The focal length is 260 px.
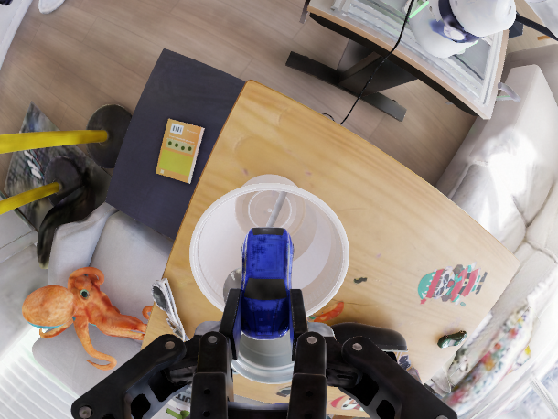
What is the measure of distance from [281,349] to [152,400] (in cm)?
23.4

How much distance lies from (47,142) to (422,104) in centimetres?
173.0

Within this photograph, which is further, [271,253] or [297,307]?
[271,253]

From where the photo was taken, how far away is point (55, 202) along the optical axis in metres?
1.185

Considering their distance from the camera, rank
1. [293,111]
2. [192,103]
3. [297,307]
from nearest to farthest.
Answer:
1. [297,307]
2. [293,111]
3. [192,103]

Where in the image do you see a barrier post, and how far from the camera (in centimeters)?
(58, 188), 112.1 centimeters

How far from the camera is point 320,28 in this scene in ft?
3.415

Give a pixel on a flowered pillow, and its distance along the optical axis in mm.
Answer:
(516, 343), 816 mm

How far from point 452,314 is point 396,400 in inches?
17.46

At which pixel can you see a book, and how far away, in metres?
(178, 135), 0.779 metres

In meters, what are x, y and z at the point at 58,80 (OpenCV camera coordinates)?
(-1.332, -0.782, 1.023)

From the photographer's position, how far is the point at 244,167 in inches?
11.78

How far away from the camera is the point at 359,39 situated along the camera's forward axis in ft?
1.742

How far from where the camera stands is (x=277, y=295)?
0.138 metres

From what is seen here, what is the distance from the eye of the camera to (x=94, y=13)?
3.035ft

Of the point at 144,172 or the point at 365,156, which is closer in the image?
the point at 365,156

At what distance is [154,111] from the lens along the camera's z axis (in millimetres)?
761

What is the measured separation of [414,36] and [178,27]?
1.118 meters

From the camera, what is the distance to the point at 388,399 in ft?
0.236

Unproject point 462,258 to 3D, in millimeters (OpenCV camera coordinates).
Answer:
(303, 81, 349)

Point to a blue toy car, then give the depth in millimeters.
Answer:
[269,253], 147 millimeters
